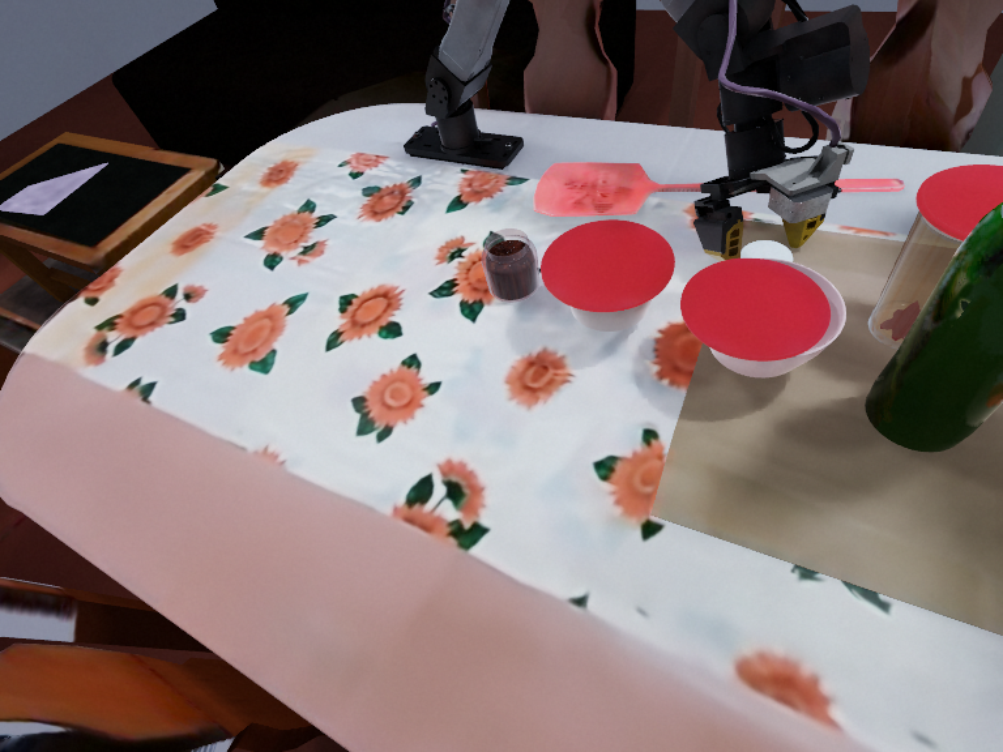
The camera sees the red-lidded tub located at (751, 317) at a depth of 47.2 cm.
The depth at the small clear jar located at (516, 276) is 60.6 cm.
From the lens, the dining chair located at (563, 55) is about 83.2 cm away.
Side to side, the width of the small clear jar located at (516, 276) is about 6.6 cm.
